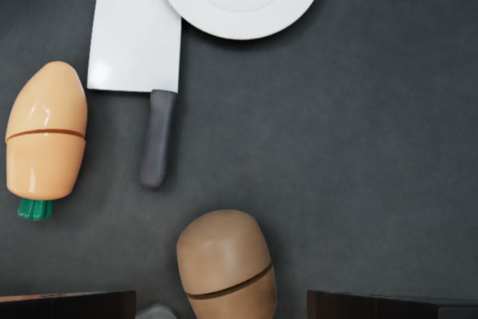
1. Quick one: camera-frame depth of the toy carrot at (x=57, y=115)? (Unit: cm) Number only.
15.4
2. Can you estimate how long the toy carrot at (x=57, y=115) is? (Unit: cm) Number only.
8.1
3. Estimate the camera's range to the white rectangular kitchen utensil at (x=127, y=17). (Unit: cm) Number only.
18.4
